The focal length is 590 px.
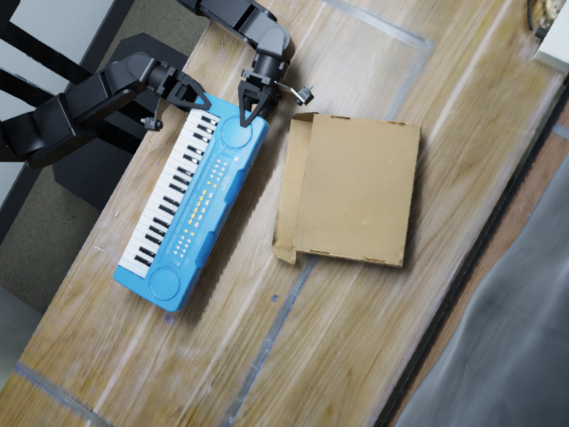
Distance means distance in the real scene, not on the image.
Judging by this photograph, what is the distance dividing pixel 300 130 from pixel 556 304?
74.1 centimetres

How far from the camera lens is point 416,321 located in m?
1.168

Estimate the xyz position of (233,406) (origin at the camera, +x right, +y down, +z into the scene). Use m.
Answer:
(-0.105, 0.399, 1.225)

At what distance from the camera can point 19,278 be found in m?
2.343

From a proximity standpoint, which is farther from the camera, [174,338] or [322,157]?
[174,338]

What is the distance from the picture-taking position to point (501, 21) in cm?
120.2

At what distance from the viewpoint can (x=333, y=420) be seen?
117.9 centimetres

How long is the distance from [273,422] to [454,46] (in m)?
0.851

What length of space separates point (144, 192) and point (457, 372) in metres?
0.785

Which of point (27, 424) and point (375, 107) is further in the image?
point (27, 424)

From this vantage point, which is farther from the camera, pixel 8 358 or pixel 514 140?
pixel 8 358

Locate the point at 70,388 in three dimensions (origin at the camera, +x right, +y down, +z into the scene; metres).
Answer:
(-0.469, 0.383, 1.306)

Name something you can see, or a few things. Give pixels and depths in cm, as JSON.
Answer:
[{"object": "blue keyboard", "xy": [214, 149], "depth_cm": 118.4}, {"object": "cardboard packing box", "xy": [353, 219], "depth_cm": 115.7}]

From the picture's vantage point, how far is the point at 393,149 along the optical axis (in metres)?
1.157

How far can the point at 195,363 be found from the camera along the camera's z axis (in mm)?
1253

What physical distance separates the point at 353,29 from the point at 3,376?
1.373 meters

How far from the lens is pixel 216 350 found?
4.090 ft

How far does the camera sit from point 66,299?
4.375 feet
